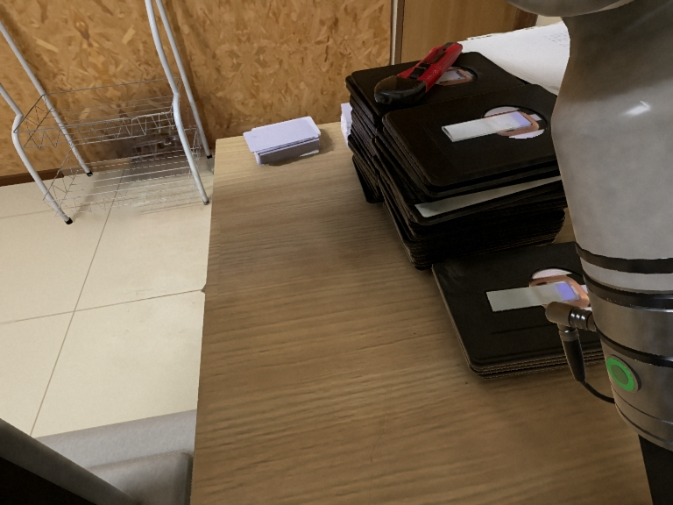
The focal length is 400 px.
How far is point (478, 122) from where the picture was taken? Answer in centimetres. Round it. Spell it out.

thirty-three centimetres

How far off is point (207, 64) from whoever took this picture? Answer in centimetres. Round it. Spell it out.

one hundred sixty-eight centimetres

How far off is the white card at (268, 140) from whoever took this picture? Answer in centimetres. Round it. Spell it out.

fifty-three centimetres

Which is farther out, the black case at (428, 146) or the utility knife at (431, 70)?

the utility knife

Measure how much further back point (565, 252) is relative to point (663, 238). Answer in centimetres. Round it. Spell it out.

twenty-three centimetres

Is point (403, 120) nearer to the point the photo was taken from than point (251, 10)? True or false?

true

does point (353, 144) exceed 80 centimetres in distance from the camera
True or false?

false

